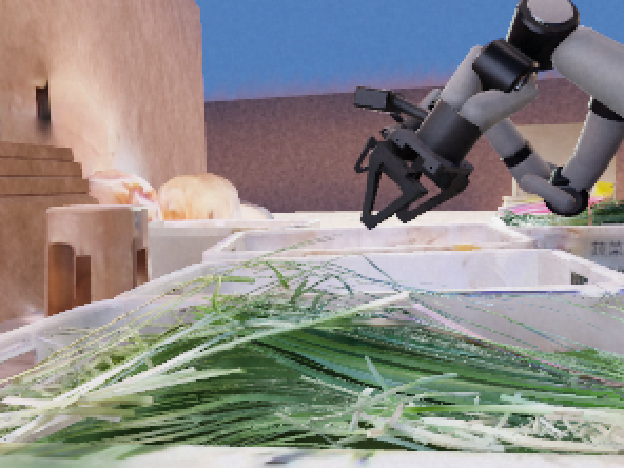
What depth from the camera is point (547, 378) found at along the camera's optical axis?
0.463 meters

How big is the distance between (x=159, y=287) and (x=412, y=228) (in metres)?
0.894

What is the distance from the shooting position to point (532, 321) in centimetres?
70.7

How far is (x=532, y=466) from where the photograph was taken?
11.32 inches

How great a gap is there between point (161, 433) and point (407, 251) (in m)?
0.869

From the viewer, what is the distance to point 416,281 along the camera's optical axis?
4.083 feet

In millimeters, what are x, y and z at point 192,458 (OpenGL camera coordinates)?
(-56, -106, -324)

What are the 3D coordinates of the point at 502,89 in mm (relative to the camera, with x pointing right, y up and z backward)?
(191, 144, -643)

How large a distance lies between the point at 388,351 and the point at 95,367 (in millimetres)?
351

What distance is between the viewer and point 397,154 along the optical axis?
65.3 centimetres

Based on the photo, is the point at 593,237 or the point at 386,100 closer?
the point at 386,100

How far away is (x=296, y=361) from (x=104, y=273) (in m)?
1.254

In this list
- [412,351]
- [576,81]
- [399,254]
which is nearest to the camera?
[412,351]

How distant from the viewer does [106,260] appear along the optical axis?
1.681m

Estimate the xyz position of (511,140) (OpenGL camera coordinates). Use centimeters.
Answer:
(38.7, 18.2, -125.4)

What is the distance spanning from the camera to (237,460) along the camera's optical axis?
0.317 m

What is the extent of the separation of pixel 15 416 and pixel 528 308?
0.514m

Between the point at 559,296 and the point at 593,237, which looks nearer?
the point at 559,296

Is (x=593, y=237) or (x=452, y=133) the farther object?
(x=593, y=237)

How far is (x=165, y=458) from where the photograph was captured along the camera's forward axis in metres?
0.326

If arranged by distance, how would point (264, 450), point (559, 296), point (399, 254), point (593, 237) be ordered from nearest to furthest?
point (264, 450), point (559, 296), point (399, 254), point (593, 237)

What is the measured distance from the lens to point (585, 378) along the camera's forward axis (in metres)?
0.465

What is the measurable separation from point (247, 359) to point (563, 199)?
34.22 inches
